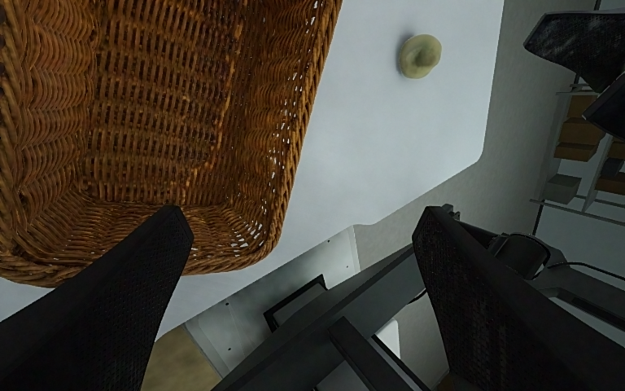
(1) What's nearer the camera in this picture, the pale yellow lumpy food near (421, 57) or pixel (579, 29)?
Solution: pixel (579, 29)
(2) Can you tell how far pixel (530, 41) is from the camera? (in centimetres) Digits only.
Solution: 17.9
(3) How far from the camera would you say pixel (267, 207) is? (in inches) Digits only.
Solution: 9.9
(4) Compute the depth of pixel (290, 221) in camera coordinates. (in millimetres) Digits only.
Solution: 367
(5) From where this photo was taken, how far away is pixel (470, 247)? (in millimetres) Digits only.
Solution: 79
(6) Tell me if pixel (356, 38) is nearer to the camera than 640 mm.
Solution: yes
